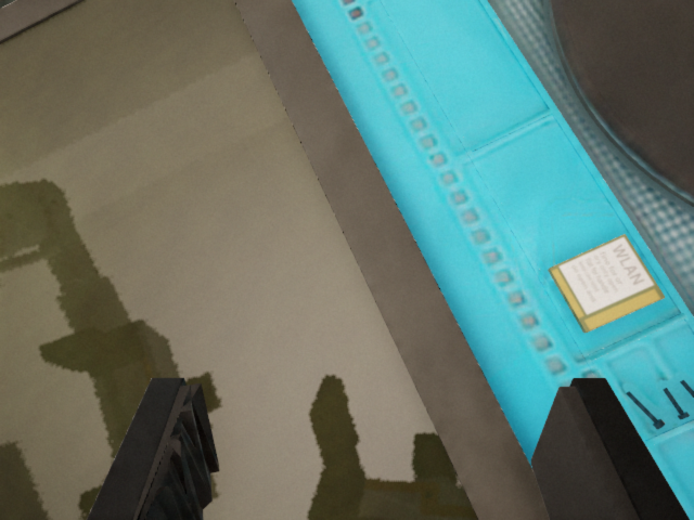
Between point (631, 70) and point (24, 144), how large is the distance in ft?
0.85

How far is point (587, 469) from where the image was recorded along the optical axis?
0.09 m

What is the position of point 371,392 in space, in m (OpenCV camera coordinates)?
(0.009, 0.047, 0.173)

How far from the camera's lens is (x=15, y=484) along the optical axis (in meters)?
0.19

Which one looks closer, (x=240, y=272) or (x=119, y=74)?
(x=240, y=272)

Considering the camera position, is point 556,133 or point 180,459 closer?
point 180,459

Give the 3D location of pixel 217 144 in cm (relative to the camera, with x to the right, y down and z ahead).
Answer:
(-5.5, -4.9, 20.7)

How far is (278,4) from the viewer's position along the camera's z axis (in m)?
0.22

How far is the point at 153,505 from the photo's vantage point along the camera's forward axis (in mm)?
77

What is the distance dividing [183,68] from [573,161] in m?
0.17

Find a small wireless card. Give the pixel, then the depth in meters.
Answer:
[592,296], 0.174 meters

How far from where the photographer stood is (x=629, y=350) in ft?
0.56

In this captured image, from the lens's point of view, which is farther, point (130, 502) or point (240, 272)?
point (240, 272)

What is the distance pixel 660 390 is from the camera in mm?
167

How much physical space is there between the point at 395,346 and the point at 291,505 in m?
0.07

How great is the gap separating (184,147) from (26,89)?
0.09 meters

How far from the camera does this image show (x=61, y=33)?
0.768 feet

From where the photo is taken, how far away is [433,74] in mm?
207
